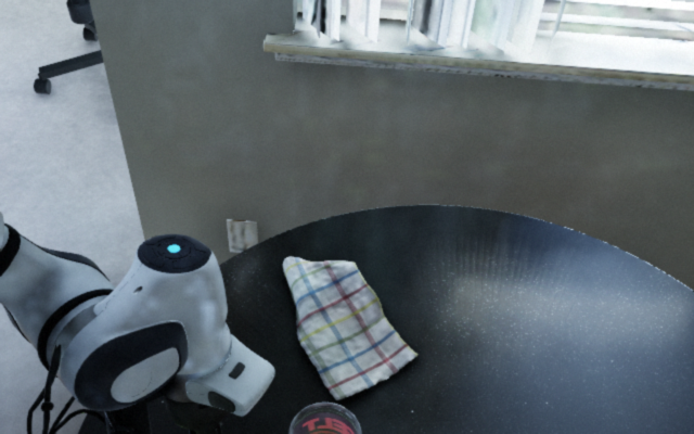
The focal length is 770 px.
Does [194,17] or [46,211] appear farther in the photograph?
[46,211]

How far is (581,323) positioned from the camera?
3.864 feet

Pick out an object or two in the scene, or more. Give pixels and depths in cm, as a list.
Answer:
- white checkered cloth (332, 327): 113.1 cm

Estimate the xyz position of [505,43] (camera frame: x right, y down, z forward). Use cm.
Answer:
(29.8, -32.4, 144.1)

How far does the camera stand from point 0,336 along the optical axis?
2002 mm

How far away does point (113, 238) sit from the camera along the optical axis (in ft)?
7.373

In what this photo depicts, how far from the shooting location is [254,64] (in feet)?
4.896

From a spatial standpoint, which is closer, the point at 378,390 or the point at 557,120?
the point at 378,390

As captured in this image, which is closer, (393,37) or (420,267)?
(420,267)

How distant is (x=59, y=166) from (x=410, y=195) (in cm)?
128.1

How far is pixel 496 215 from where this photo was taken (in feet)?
4.352

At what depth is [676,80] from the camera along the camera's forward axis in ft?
4.614

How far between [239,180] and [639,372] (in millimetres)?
954

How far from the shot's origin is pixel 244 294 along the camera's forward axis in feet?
3.899

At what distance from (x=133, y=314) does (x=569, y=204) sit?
122.8cm

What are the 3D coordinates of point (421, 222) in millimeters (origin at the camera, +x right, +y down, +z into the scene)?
(126, 10, 1307)

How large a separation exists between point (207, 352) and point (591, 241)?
0.762 meters

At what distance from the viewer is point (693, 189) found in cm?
165.2
